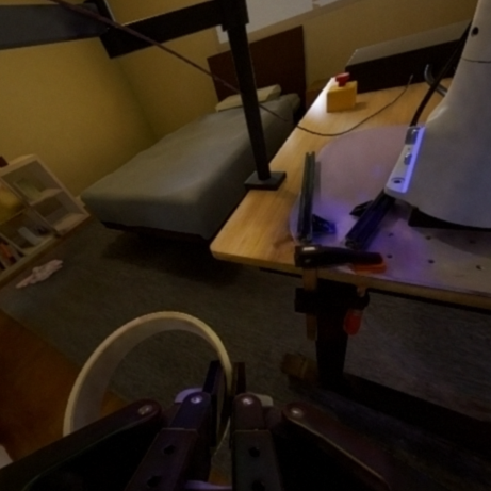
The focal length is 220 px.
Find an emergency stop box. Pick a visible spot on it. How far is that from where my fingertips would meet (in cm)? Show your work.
Where the fingertips would meet: pixel (228, 380), depth ≈ 13.0 cm
Emergency stop box: pixel (342, 100), depth ≈ 68.2 cm
Forward = object depth - fingertip depth = 68.2 - 13.0 = 55.2 cm
Right of the fingertips ≈ 31.8 cm
Down from the fingertips ≈ -53.7 cm
Total distance = √(forward² + right² + down²) = √(55.2² + 31.8² + (-53.7)²) = 83.3 cm
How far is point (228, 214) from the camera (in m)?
1.404
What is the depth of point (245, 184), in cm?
48.7
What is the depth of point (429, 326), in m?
0.907
